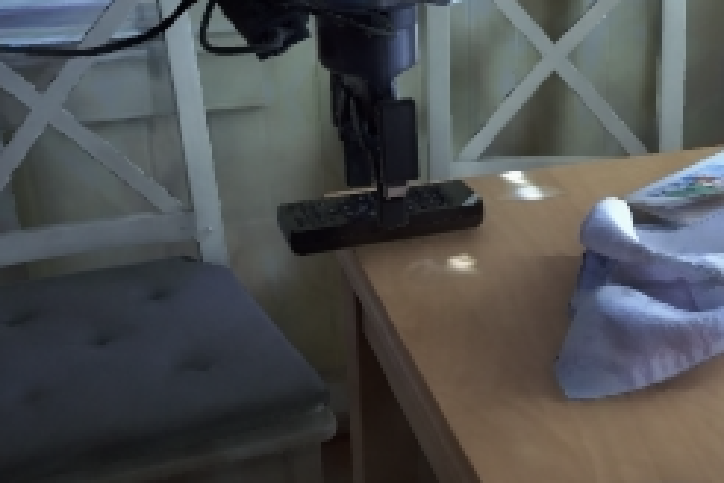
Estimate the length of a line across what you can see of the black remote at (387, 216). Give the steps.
Physical size ≈ 16.2 cm
Edge pixels: (279, 232), (482, 203)
Size in the image = √((482 − 279)² + (232 − 203)²) = 205 px
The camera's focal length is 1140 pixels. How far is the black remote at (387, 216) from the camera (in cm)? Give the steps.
Depth = focal length × physical size / size in the image = 1140 × 16.2 / 205 = 90.1 cm
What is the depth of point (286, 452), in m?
1.20
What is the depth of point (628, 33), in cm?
182.9
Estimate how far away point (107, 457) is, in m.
1.11
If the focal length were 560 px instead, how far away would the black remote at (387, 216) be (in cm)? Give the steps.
Depth = focal length × physical size / size in the image = 560 × 16.2 / 205 = 44.3 cm
